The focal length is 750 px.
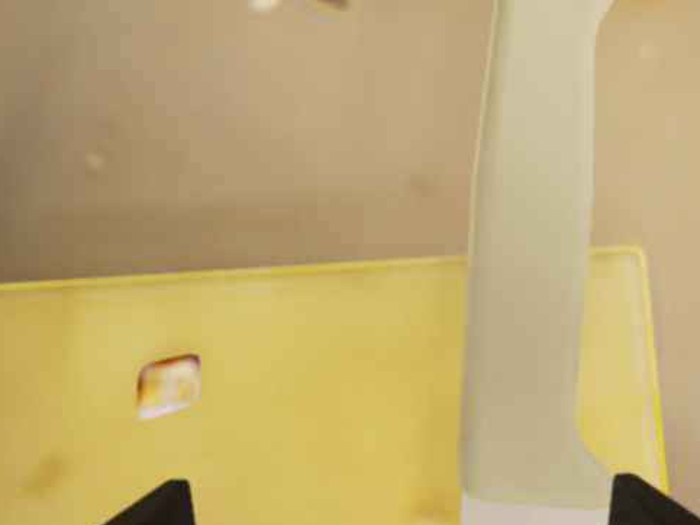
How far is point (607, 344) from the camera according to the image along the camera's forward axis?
0.194m

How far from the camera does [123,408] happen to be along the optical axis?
0.203m

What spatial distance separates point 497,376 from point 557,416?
17 mm

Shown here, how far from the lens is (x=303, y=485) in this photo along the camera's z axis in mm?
197

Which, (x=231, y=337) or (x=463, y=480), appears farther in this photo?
(x=231, y=337)

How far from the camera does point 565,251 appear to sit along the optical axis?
0.177 metres

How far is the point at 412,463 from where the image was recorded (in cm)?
19.5

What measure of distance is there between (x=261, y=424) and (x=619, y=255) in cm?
10.5

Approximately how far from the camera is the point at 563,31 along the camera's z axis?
183 mm

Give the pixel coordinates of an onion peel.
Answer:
(176, 380)

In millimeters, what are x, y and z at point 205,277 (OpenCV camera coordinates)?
(-38, 4, 205)

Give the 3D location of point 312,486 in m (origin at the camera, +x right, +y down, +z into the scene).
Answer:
(-0.009, 0.058, 0.196)

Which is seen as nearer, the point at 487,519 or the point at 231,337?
the point at 487,519

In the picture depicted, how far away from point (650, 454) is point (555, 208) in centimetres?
7.0

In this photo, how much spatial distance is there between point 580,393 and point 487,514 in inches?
1.56

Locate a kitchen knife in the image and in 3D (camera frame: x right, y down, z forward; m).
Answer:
(518, 488), at (0.039, 0.052, 0.172)

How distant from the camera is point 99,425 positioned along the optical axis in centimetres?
20.3

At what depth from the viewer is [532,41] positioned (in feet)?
0.603
